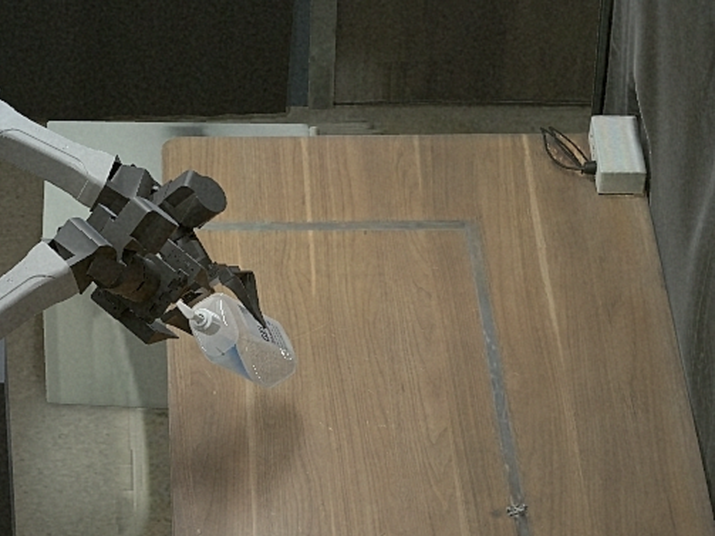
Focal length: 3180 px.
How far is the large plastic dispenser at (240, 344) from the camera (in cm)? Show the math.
True size ≈ 8.2 cm
Edges: (227, 370), (254, 318)
Size in pixels = sqrt((254 - 227)^2 + (370 - 318)^2) = 59 px
Depth = focal length * true size / size in pixels = 3180 * 8.2 / 59 = 442.0 cm
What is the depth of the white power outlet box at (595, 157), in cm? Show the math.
True size ≈ 12.9 cm
Edges: (558, 165), (642, 149)
Size in pixels = sqrt((642 - 558)^2 + (165 - 149)^2) = 86 px
Depth = focal length * true size / size in pixels = 3180 * 12.9 / 86 = 477.0 cm
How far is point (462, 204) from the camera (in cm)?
482.4
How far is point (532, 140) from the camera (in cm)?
494.3
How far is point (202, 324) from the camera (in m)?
4.213
